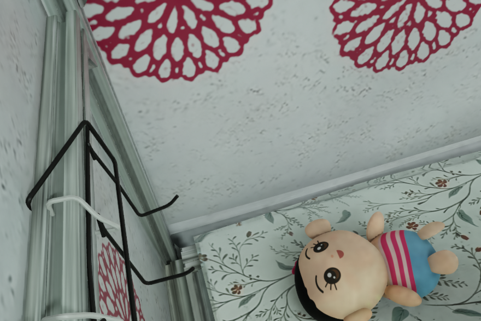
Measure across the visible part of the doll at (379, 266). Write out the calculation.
Actual size ~ 18.1 cm
Edges: (294, 277), (456, 257)
Apparent size = sqrt((456 - 294)**2 + (277 - 257)**2) = 163 px
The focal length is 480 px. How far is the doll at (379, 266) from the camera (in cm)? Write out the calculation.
Distance = focal length * actual size / apparent size = 480 * 18.1 / 163 = 53.3 cm
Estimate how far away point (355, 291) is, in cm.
53.7
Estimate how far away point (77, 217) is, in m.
0.279
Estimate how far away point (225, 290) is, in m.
0.664
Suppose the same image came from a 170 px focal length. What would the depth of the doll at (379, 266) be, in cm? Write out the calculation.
Distance = focal length * actual size / apparent size = 170 * 18.1 / 163 = 18.9 cm
